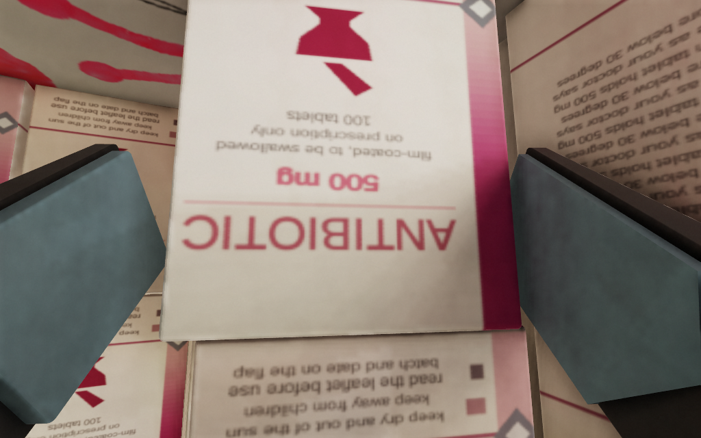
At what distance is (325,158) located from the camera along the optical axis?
2.37 inches

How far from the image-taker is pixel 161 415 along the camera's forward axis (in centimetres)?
13.6

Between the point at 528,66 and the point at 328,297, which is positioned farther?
the point at 528,66

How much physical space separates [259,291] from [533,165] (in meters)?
0.059

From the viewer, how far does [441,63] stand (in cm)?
6.7

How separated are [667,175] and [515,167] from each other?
2.8 cm

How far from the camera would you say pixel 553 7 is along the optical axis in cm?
8.4

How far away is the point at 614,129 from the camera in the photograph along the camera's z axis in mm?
69

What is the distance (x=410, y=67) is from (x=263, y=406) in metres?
0.075

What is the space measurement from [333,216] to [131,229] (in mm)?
41

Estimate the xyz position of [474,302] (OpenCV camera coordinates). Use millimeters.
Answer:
(25, 17, 60)

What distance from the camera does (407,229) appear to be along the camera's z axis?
0.198ft

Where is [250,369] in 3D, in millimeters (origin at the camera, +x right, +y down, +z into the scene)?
(-19, 28, 57)

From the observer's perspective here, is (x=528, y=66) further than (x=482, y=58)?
Yes

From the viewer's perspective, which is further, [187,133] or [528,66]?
[528,66]

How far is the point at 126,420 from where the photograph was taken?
131 millimetres

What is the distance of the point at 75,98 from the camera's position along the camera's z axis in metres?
0.140

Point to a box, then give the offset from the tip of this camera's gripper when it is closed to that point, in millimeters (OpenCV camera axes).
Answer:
[304,140], offset (-4, -13, -11)
